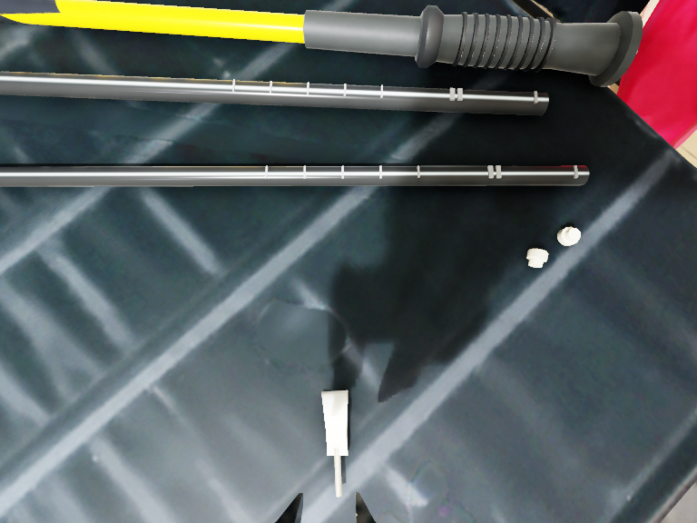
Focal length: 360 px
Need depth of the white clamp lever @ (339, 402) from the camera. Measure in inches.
8.5 in
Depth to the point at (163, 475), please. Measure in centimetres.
21.6 cm
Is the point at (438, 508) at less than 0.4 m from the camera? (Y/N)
Y
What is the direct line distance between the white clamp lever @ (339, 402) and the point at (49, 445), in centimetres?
17.7 cm
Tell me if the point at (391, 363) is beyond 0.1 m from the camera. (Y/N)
Y
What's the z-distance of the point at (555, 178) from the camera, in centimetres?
23.5 cm
